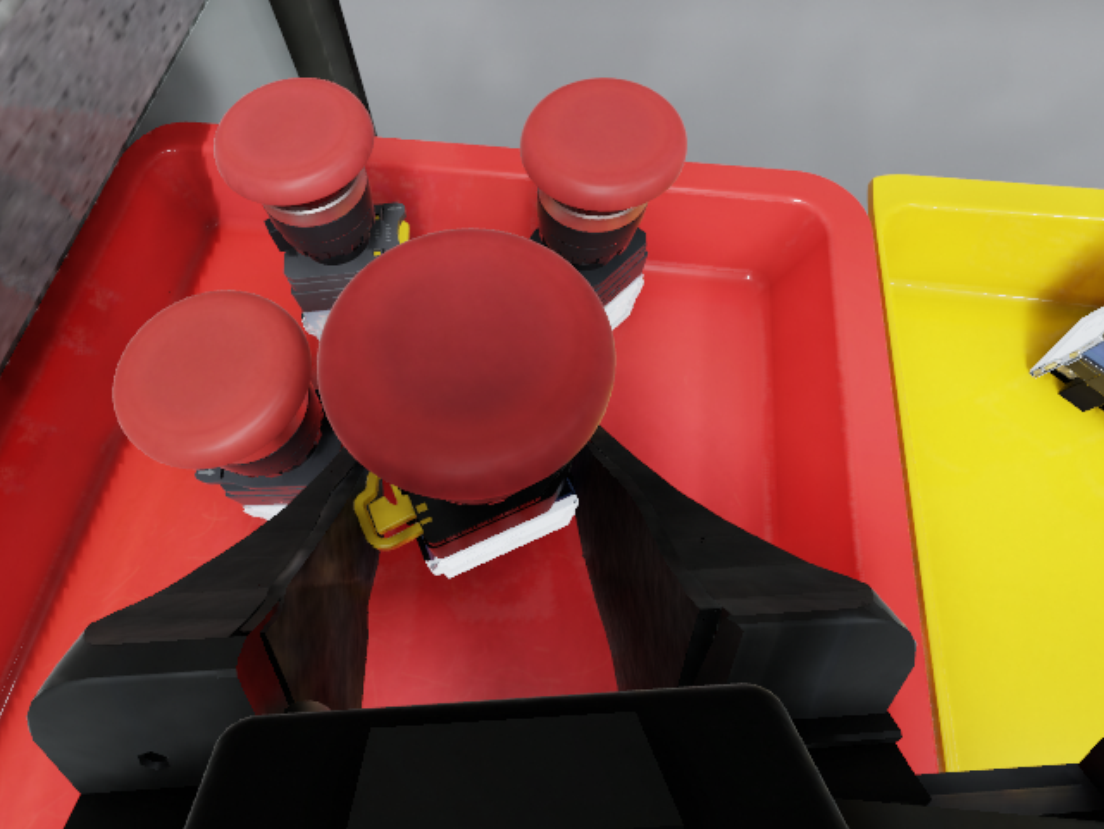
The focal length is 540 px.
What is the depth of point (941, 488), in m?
0.16
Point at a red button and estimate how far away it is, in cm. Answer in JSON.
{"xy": [493, 400], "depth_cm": 6.0}
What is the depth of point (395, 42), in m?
0.29
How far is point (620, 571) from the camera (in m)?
0.09
